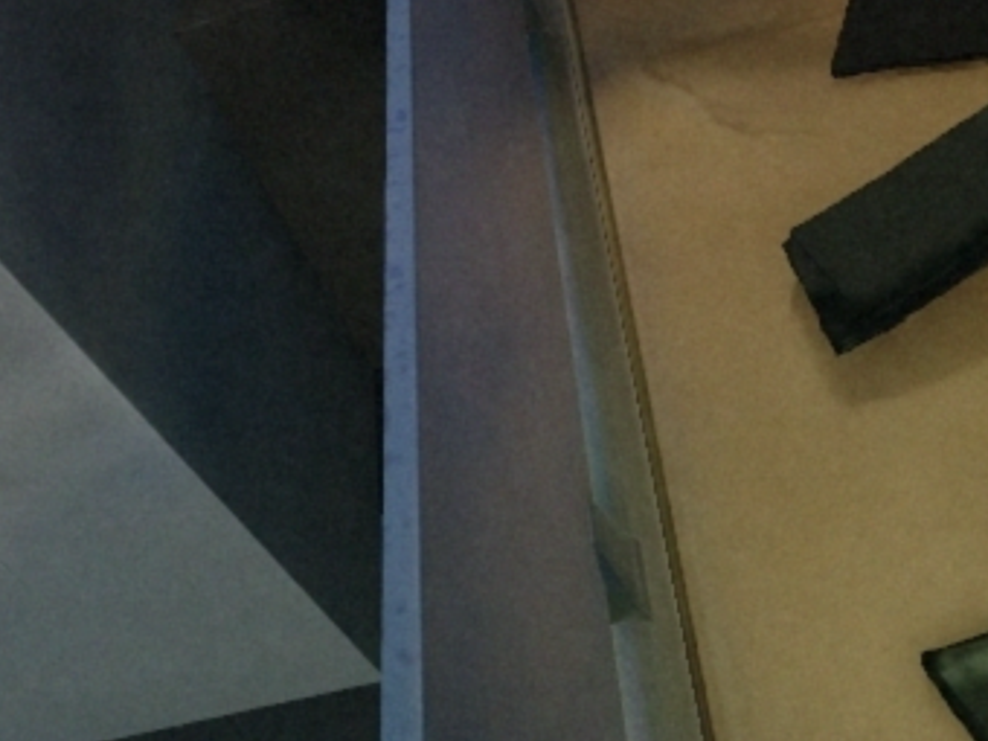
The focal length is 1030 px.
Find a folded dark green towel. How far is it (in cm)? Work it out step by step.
Pixel: (948, 210)
Edges: (901, 162), (972, 275)
Apparent size = sqrt((972 - 901)^2 + (275 - 162)^2) = 133 px
Actual size ≈ 8.7 cm
Depth = focal length * actual size / apparent size = 1030 * 8.7 / 133 = 67.4 cm
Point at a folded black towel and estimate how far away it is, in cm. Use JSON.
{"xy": [980, 15], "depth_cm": 84.3}
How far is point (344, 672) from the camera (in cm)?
145.1
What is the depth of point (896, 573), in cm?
58.9
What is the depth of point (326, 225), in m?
1.621
